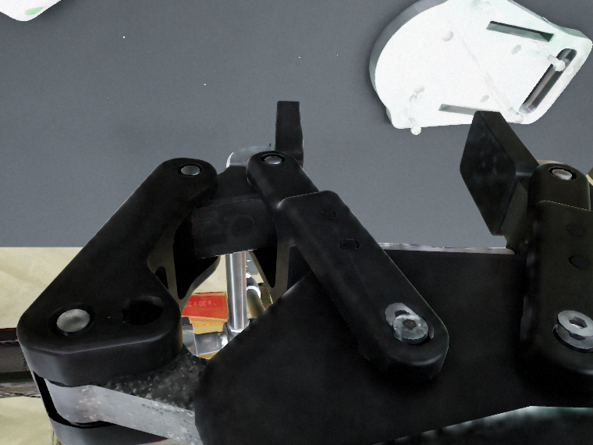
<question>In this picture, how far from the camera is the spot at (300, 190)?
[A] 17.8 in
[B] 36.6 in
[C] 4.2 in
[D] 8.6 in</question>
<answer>C</answer>
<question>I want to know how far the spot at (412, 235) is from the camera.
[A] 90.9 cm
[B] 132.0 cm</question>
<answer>A</answer>
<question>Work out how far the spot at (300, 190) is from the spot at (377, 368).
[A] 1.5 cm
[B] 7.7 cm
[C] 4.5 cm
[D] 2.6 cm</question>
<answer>C</answer>
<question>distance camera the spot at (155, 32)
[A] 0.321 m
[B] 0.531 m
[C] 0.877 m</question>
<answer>B</answer>
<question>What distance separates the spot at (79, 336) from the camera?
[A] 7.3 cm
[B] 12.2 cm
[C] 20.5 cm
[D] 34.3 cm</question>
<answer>A</answer>
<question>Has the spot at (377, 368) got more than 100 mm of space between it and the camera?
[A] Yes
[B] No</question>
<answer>B</answer>
